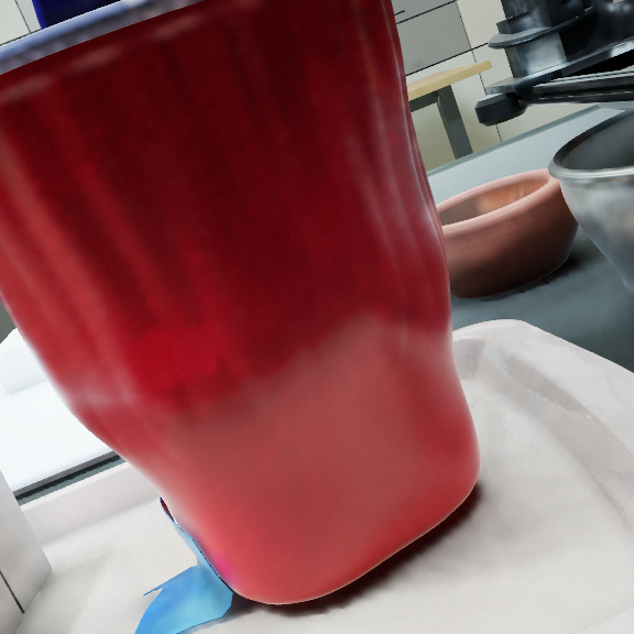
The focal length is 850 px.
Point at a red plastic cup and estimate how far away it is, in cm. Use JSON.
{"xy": [264, 162], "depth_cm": 13.1}
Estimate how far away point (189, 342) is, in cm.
13.9
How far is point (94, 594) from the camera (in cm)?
20.1
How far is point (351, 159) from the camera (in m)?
0.139
